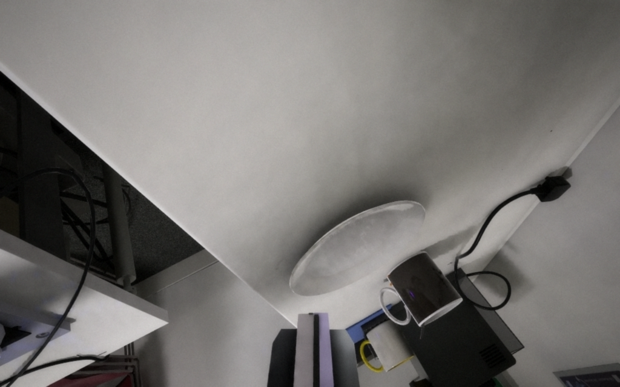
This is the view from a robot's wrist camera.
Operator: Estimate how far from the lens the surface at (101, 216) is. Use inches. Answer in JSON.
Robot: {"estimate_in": 53.7}
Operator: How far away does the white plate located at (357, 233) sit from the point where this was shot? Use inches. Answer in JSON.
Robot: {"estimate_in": 15.3}
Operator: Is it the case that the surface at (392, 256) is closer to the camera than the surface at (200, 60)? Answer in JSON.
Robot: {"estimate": false}
